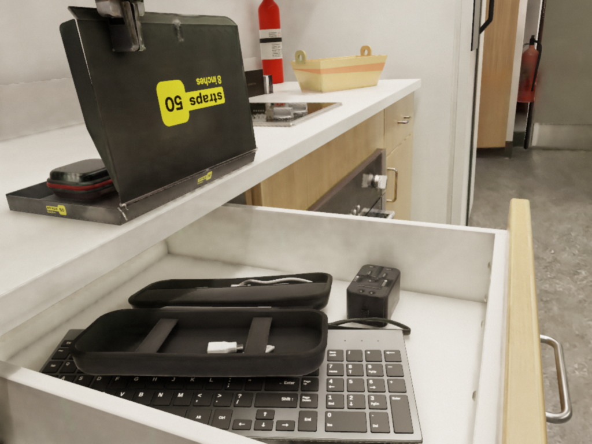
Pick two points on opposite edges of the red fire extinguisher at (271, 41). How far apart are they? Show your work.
Actual size ≈ 8.5 cm
Edges: (259, 42), (282, 41)
Size in the image = √((282 − 259)² + (42 − 41)²) = 23 px
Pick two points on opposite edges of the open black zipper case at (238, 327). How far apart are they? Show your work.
Actual size ≈ 32.3 cm
Edges: (78, 335), (391, 320)
Size in the image = √((391 − 78)² + (335 − 320)²) = 313 px
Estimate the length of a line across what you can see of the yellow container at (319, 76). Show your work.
Actual size ≈ 29.5 cm
Edges: (294, 73), (383, 66)
Size in the image = √((383 − 294)² + (73 − 66)²) = 89 px
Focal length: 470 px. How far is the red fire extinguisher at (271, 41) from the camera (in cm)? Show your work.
Depth = focal length × actual size ÷ size in the image = 470 × 8.5 ÷ 23 = 173.7 cm
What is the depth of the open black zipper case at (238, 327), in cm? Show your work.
Depth = focal length × actual size ÷ size in the image = 470 × 32.3 ÷ 313 = 48.5 cm
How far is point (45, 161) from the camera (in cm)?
72.9
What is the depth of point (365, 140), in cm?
119.6
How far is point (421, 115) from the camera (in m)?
1.811
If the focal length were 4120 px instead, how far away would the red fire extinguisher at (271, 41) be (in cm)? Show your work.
Depth = focal length × actual size ÷ size in the image = 4120 × 8.5 ÷ 23 = 1522.6 cm
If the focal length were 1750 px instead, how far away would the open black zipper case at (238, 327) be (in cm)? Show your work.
Depth = focal length × actual size ÷ size in the image = 1750 × 32.3 ÷ 313 = 180.6 cm
